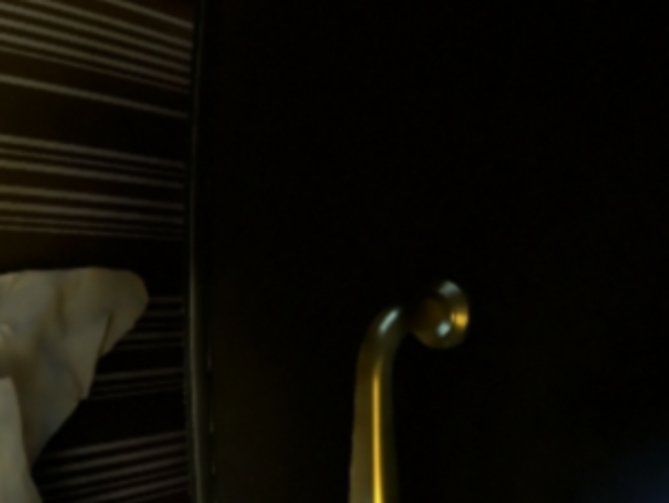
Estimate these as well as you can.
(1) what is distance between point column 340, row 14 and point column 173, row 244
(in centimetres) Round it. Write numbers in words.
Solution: Twenty-eight centimetres.
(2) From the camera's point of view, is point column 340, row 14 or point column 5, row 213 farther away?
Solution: Point column 5, row 213.
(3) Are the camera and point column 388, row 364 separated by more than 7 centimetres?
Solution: Yes.
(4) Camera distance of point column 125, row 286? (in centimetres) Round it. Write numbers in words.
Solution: Thirty-eight centimetres.
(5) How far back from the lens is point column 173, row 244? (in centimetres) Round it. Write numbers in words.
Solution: Forty-two centimetres.
